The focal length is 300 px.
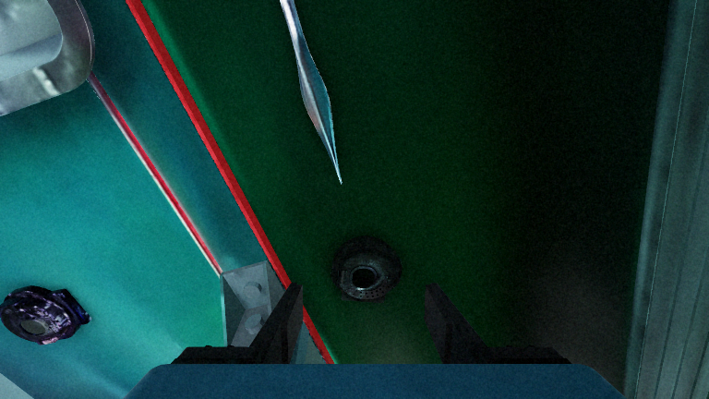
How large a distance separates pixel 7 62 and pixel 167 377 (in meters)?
0.17

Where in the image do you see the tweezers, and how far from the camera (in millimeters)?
(309, 78), 160 millimeters

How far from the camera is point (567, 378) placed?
0.09 meters

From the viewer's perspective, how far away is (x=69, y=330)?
0.23m

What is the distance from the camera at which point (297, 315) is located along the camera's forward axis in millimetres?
161

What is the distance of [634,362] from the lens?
260mm

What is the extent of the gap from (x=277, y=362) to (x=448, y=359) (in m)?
0.08

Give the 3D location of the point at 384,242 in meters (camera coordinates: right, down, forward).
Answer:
(0.021, 0.030, 0.211)

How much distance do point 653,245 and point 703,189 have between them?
44 millimetres

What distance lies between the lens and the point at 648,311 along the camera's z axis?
0.23m

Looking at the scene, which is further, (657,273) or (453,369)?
(657,273)

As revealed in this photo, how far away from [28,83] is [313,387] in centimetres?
18.0

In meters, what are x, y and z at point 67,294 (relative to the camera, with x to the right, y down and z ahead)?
(-0.213, 0.070, 0.224)

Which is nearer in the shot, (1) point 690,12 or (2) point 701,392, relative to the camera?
(1) point 690,12

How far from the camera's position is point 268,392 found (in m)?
0.08

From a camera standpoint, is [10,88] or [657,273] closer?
[10,88]

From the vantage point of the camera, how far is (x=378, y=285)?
8.41 inches

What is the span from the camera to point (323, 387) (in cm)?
8.2
